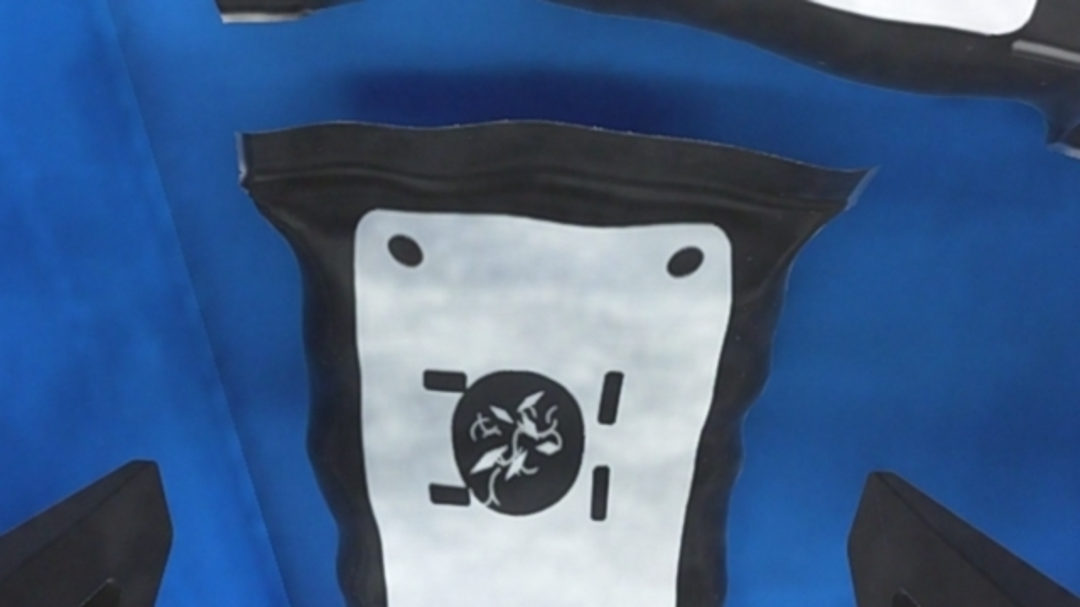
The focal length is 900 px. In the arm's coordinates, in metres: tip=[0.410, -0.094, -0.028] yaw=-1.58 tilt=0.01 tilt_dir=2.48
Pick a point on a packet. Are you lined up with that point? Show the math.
Packet: at (589, 459)
Where the gripper would land: (518, 393)
Gap right in the picture ~ 0.011 m
Gap up in the picture ~ -0.013 m
Picture right, in the arm's axes = (cos(yaw), sin(yaw)) = (cos(-1.58), sin(-1.58)) = (-0.009, -1.000)
Picture up, in the arm's axes = (-sin(yaw), cos(yaw)) = (1.000, -0.009)
Move = gap right * picture right + gap up * picture up = 0.011 * (-0.009, -1.000) + (-0.013) * (1.000, -0.009) = (-0.013, -0.011) m
Target = tip + move = (0.410, -0.094) + (-0.013, -0.011) = (0.397, -0.105) m
Length of the move = sqrt((-0.013)**2 + (-0.011)**2) = 0.017 m
Lined up (within 0.02 m)? 0.017 < 0.02, so yes
